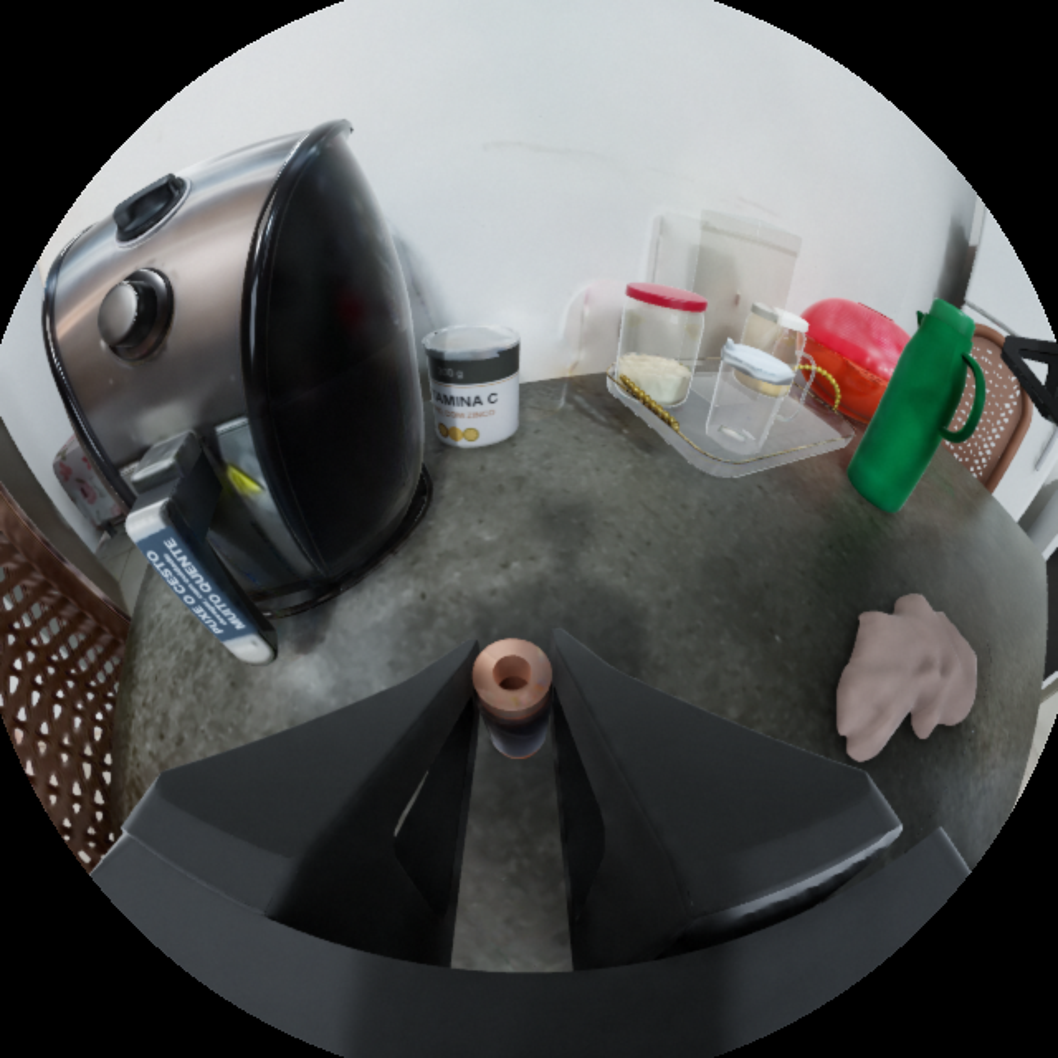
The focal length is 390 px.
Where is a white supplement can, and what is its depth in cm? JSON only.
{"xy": [455, 387], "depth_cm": 33.6}
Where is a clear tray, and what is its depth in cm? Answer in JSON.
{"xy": [670, 422], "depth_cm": 36.6}
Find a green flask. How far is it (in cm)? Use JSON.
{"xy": [913, 445], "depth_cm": 26.8}
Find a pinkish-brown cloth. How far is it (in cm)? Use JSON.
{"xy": [918, 657], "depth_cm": 18.2}
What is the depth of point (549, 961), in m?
0.102
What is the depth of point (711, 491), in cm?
34.5
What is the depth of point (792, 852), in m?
0.013
